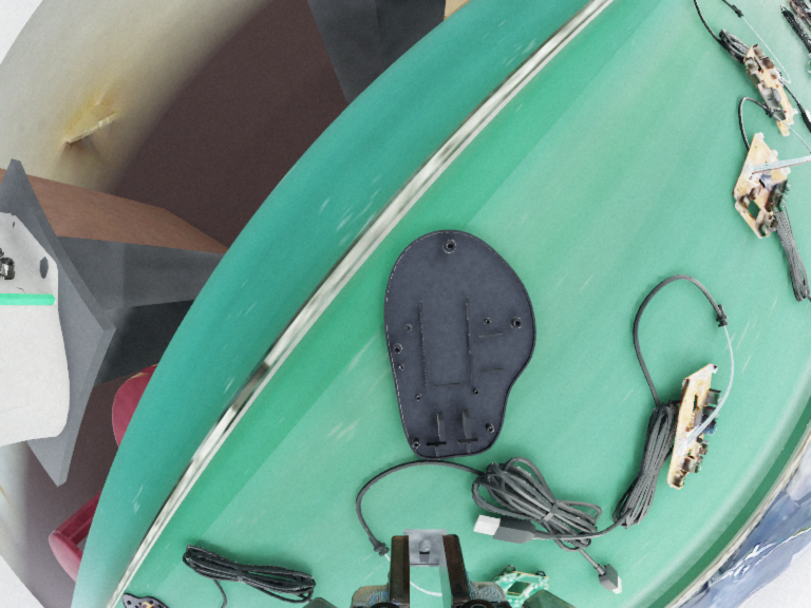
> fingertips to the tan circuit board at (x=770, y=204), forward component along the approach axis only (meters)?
about 0.038 meters
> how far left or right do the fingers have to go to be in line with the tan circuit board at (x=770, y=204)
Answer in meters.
right: 0.253 meters
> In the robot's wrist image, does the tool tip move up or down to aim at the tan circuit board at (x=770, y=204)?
up
